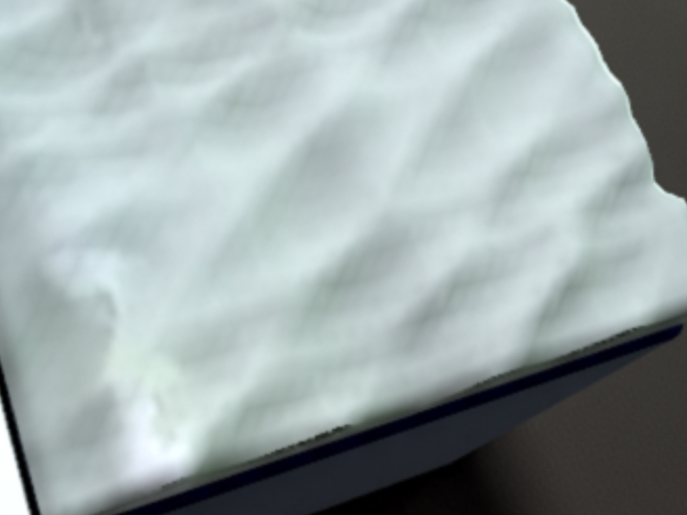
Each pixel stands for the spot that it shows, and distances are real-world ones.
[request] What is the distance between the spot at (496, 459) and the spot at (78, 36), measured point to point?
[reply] 91.1 cm.
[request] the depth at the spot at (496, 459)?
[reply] 139.4 cm.
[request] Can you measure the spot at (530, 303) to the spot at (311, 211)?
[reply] 18.6 cm.
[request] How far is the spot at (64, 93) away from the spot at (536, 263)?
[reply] 38.7 cm.
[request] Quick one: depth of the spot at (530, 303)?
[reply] 71.1 cm.
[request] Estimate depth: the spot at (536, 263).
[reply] 74.0 cm.
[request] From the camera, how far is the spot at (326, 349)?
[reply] 69.0 cm.
